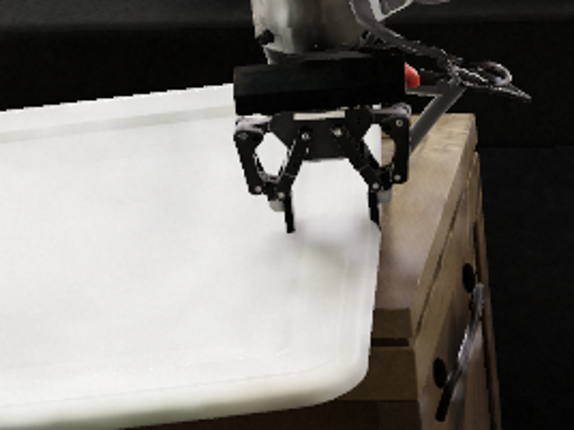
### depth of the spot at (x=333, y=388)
~3.44 metres

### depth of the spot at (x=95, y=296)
~3.66 metres

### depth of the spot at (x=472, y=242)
~3.93 metres

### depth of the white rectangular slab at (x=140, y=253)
~3.72 metres

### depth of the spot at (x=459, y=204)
~3.85 metres

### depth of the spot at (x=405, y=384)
~3.63 metres

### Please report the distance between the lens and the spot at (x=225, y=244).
~3.70 metres

